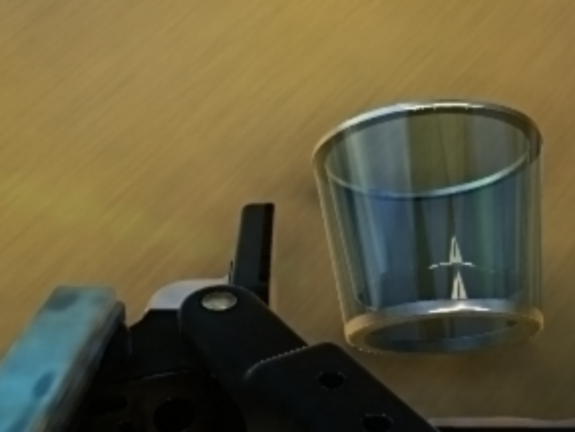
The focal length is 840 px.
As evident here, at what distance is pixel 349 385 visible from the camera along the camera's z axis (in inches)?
3.70

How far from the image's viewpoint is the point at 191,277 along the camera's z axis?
197mm

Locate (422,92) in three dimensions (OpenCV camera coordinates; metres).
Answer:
(0.036, -0.032, 0.220)

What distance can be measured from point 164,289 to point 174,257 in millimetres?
65

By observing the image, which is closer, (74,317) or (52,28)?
(74,317)

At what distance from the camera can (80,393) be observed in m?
0.101

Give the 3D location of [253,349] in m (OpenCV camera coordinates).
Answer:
(-0.004, 0.017, 0.108)

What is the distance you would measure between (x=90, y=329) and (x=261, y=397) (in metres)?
0.025

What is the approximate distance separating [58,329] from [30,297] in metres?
0.093

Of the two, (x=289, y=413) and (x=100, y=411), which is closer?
(x=289, y=413)

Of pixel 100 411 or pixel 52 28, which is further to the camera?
pixel 52 28

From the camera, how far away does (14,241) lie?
20.2 centimetres

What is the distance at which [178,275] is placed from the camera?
0.197 metres

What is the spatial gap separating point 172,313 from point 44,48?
0.128 m

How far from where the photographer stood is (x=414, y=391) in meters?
0.183

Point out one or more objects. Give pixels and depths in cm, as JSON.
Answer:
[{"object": "small glass", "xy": [464, 269], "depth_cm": 15.2}]

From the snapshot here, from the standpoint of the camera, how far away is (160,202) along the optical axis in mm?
207

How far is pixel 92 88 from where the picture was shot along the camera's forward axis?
0.223 meters
